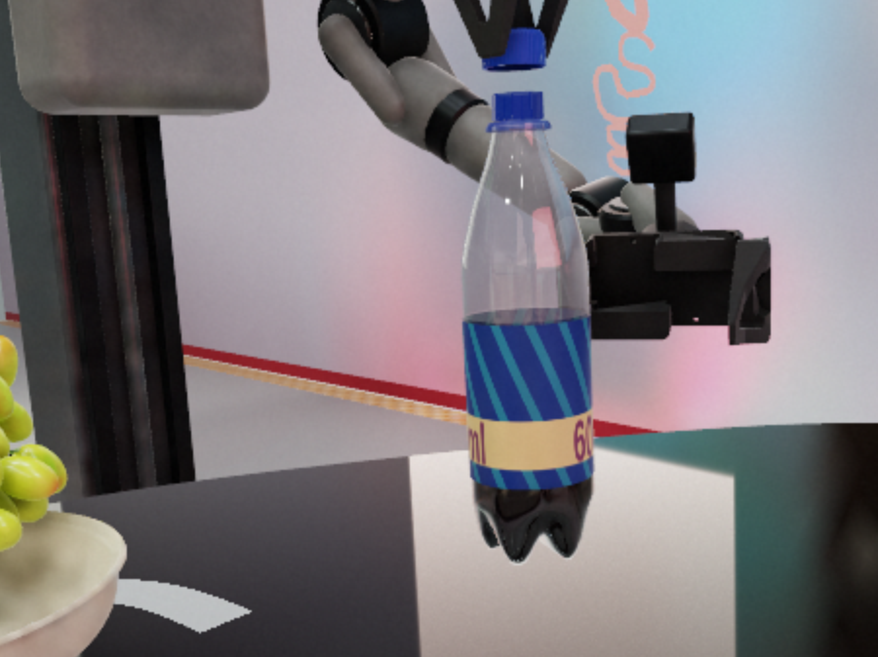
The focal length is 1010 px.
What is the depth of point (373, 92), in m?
0.87
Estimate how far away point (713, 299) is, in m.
0.67
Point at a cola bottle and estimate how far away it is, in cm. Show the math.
Position in the image: (537, 219)
Edge pixels: (519, 91), (533, 549)
Size in pixels = √((533 − 519)² + (549 − 91)²) = 458 px
True size ≈ 22.0 cm
Depth = focal length × true size ÷ size in pixels = 1010 × 22.0 ÷ 458 = 48.5 cm
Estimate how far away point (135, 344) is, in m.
0.83
